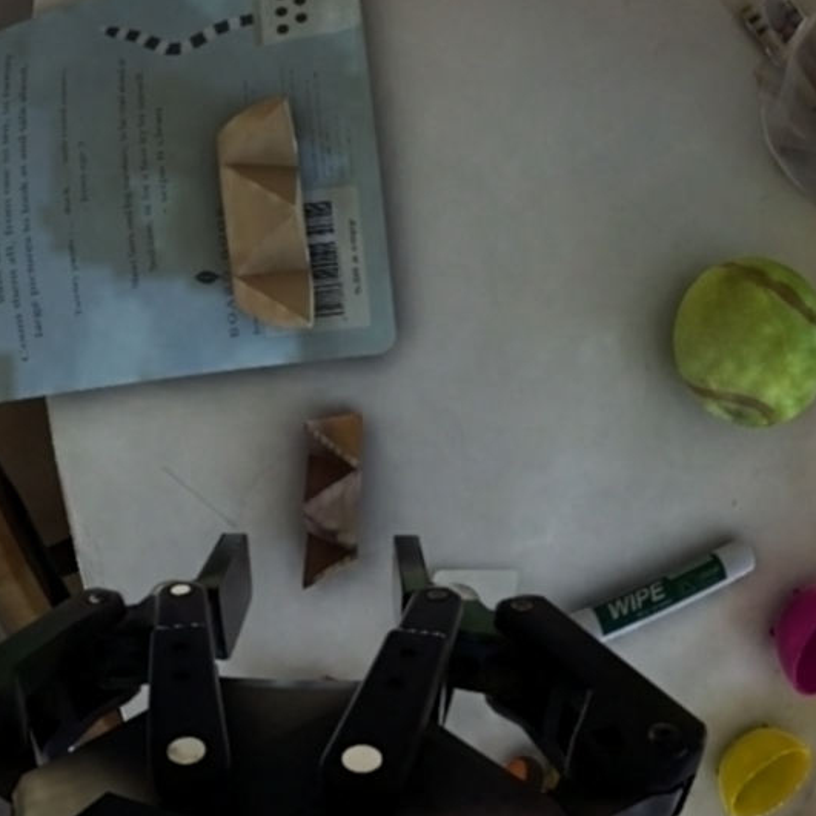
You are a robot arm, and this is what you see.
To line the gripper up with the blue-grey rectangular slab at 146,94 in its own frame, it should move 6.6 cm left and 15.7 cm up.
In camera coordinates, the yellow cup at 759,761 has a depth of 23.0 cm.
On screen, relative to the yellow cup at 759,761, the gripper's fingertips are higher.
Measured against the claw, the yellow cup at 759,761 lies right.
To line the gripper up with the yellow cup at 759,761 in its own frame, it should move 22.7 cm right and 14.6 cm down.
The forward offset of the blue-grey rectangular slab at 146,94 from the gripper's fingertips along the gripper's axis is 4.1 cm.
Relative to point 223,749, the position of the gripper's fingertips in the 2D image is higher.
